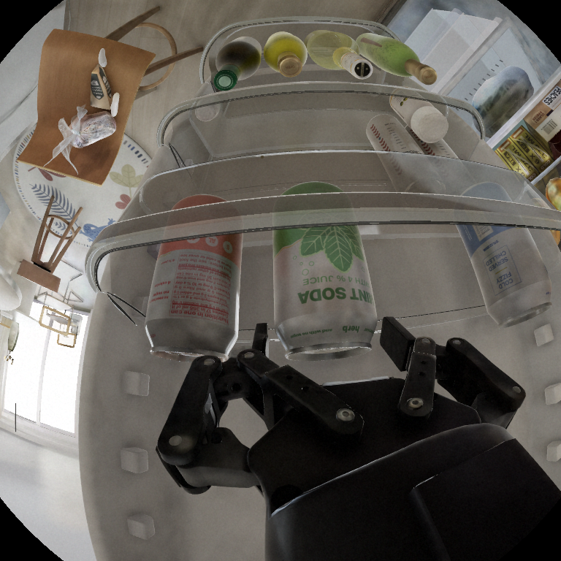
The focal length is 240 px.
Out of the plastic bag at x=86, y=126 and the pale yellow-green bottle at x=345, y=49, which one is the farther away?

The plastic bag is deeper.

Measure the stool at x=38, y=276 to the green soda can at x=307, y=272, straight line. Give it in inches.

Around 74.4 inches.

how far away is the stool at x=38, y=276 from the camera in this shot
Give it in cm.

Around 106.7 centimetres.

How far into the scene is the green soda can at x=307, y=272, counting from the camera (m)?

It's 0.136 metres away.

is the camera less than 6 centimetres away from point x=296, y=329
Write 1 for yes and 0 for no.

0

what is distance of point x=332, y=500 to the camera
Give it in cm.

I'd estimate 3.0 centimetres.

